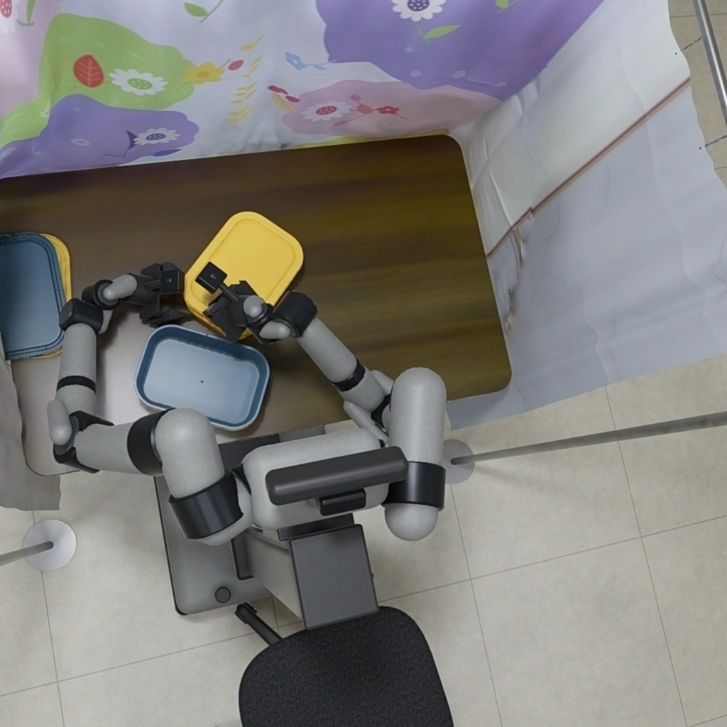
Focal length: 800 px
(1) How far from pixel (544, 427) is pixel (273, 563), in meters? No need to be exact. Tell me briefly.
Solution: roughly 1.4 m
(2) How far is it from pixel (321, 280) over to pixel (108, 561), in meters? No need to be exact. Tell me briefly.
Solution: About 1.1 m, straight-line.
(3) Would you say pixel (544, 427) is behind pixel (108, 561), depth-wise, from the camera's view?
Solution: yes
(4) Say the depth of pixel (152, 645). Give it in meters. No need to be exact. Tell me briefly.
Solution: Roughly 2.2 m.
